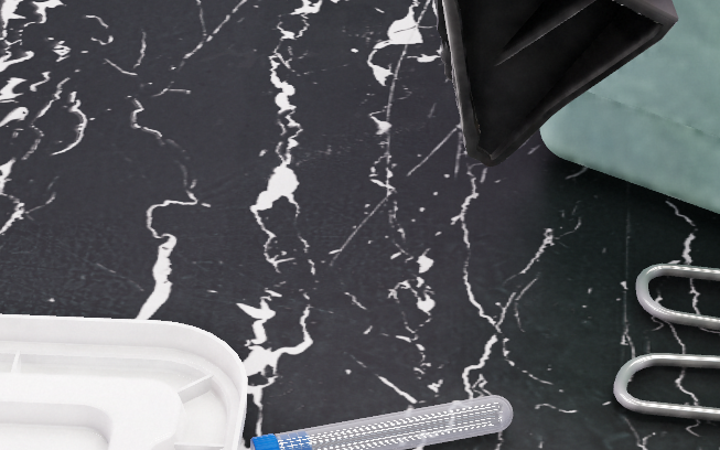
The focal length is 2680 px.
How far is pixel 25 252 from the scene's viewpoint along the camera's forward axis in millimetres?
936

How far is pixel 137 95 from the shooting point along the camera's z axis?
3.315ft

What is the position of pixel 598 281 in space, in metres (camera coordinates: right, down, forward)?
(0.082, 0.020, 0.919)

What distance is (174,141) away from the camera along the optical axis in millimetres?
987

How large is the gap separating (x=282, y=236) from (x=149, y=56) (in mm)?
125

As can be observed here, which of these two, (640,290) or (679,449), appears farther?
(640,290)

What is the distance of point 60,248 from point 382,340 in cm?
12.3

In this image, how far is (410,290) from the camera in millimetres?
917

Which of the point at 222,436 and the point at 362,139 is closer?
the point at 222,436

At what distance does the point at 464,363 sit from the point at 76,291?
13.8 centimetres

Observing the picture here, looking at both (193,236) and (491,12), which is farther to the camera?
(193,236)

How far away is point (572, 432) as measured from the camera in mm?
859

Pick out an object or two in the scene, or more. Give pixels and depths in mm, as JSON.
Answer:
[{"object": "blue capped test tube", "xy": [375, 438], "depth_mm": 843}]

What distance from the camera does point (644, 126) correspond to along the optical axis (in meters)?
0.930

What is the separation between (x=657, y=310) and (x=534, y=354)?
4.6 cm

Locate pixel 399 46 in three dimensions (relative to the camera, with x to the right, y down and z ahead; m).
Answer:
(0.015, -0.069, 1.034)

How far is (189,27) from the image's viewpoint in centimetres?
104.7

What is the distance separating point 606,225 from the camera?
94.4cm
